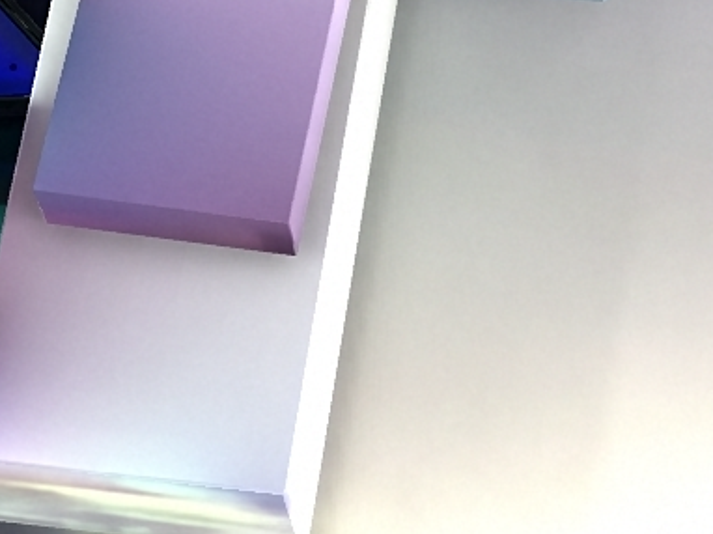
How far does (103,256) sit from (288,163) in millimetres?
59

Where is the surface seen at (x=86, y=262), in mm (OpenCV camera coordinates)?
(-73, -1, 843)

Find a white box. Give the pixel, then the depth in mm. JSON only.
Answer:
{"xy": [185, 355], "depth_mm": 829}

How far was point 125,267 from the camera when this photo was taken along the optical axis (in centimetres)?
84.1

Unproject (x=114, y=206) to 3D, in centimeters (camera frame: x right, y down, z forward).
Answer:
(-6.5, -1.6, 82.9)

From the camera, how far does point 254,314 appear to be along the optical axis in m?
0.832

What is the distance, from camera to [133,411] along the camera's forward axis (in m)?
0.823

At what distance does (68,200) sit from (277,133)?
2.32 inches

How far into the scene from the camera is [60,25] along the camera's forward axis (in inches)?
34.41

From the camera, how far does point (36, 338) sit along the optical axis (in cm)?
83.5

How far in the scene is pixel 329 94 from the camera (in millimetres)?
855

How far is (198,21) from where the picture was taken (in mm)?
846

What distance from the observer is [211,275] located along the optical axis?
2.749ft

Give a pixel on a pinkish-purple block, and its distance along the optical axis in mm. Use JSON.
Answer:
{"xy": [258, 25], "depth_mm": 844}

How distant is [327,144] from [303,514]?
101mm

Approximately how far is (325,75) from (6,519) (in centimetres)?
15.3
